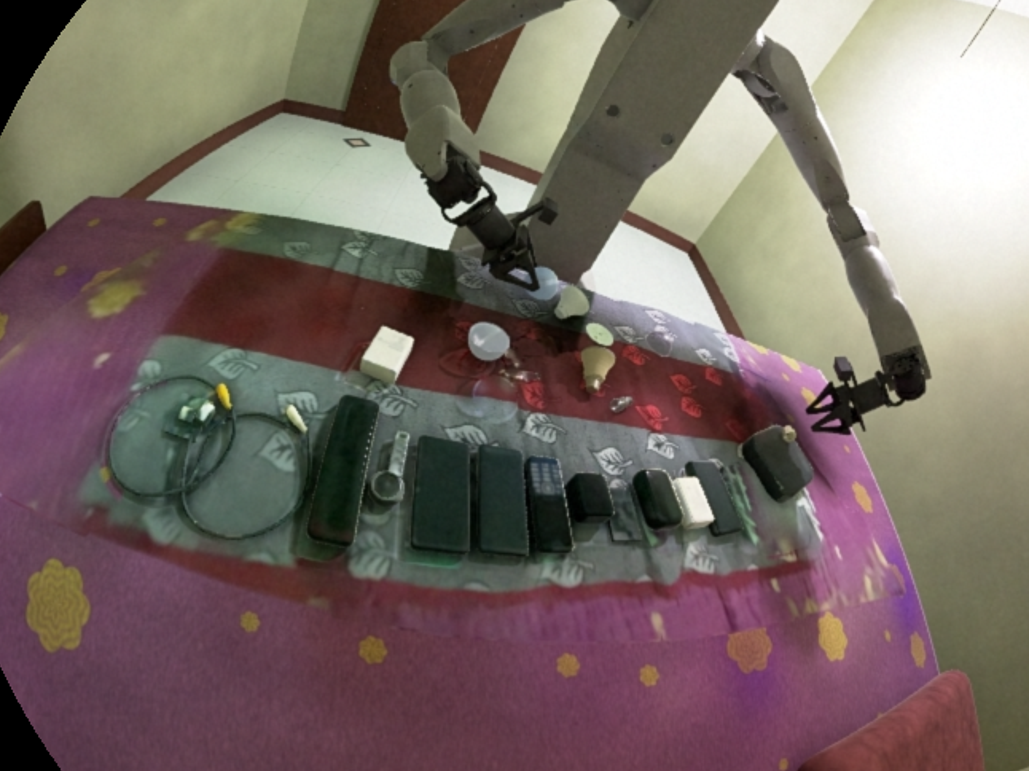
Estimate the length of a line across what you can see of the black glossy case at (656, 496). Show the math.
Real size ≈ 8.8 cm
Opposite edges: (647, 468), (668, 530)
Size in the image = √((668 − 647)² + (530 − 468)²) = 65 px
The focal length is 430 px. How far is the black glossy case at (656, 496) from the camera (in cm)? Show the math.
Distance from the camera = focal length × real size / size in the image = 430 × 8.8 / 65 = 58.2 cm
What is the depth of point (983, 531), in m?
0.941
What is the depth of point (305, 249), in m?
0.574
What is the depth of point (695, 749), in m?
0.369
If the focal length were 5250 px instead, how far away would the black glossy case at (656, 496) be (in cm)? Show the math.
Distance from the camera = focal length × real size / size in the image = 5250 × 8.8 / 65 = 710.8 cm
